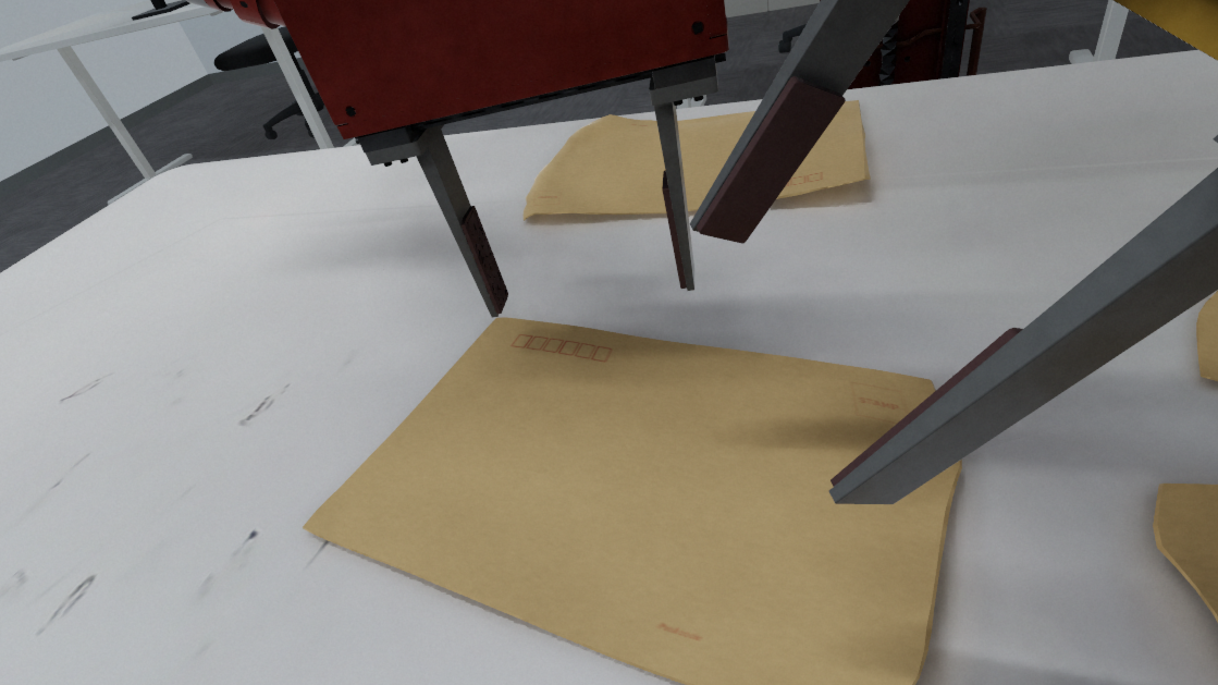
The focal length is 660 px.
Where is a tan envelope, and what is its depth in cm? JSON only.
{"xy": [646, 442], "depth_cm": 28.7}
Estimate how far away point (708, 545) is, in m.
0.24
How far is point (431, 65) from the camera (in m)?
0.26
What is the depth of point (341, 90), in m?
0.27
